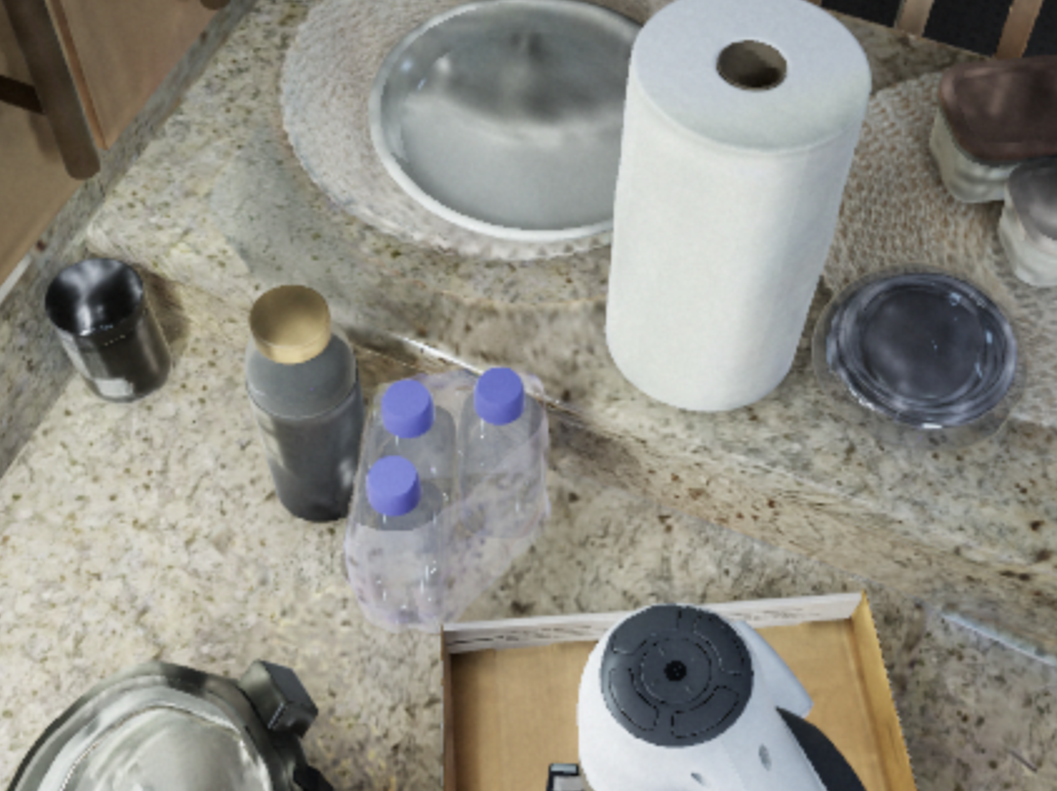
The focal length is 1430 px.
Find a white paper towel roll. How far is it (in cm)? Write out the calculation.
Location: (690, 196)
Edge pixels: (618, 170), (836, 227)
Size in pixels = √((836 - 618)² + (227 - 170)²) = 225 px
Real size ≈ 14.8 cm
Depth = focal length · real size / size in pixels = 1430 · 14.8 / 225 = 94.1 cm
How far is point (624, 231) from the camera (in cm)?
96.3
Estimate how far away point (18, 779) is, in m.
0.952
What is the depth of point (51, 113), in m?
0.466
